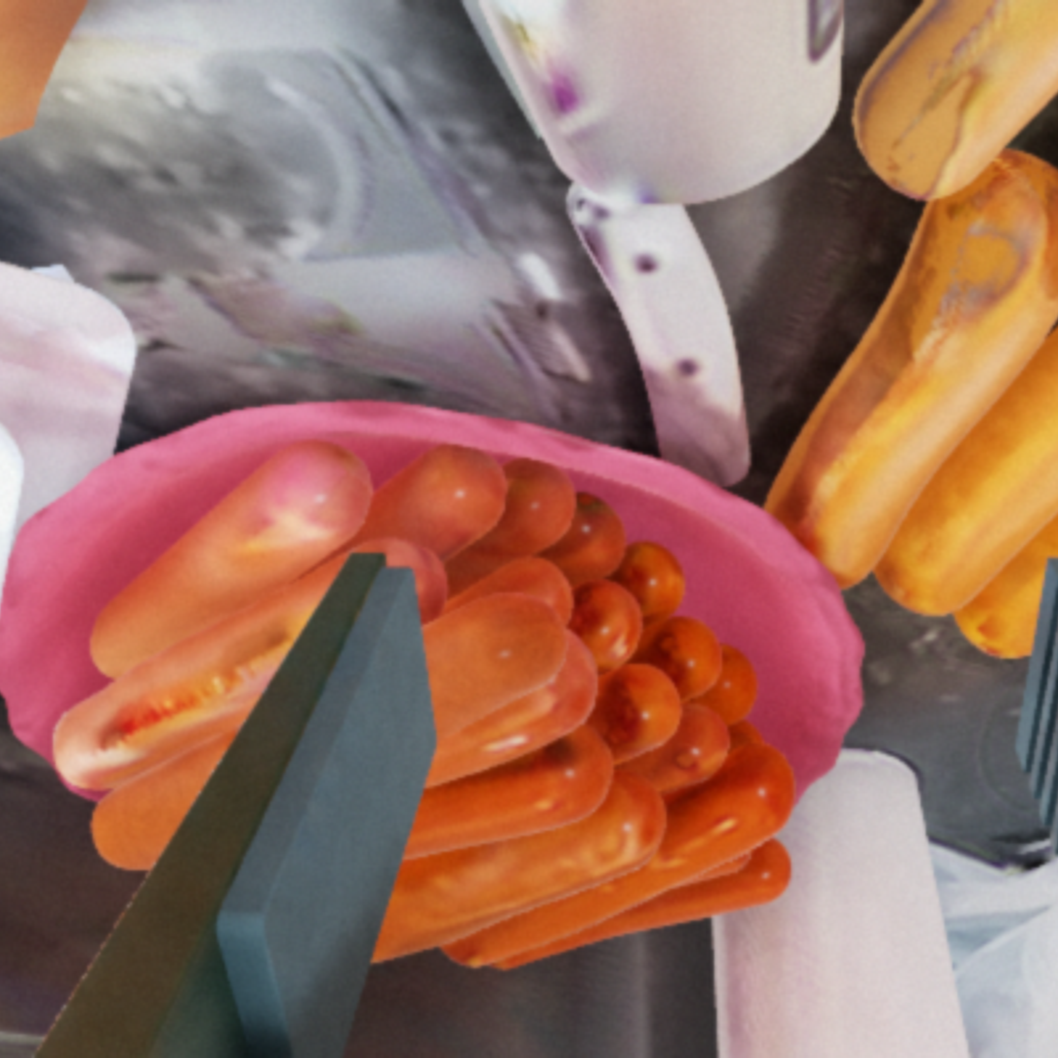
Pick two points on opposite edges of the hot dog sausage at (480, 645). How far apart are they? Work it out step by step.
Real span ≈ 2.2 cm
Opposite edges: (460, 608), (510, 701)
Span in pixels = √((510 - 460)² + (701 - 608)²) = 106 px
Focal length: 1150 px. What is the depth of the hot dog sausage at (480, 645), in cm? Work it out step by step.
Depth = focal length × real span / span in pixels = 1150 × 2.2 / 106 = 23.9 cm
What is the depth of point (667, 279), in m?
0.23
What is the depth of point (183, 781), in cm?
25.7
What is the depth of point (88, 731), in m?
0.27
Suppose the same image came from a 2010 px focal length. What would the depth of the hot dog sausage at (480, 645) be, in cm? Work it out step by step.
Depth = focal length × real span / span in pixels = 2010 × 2.2 / 106 = 41.7 cm
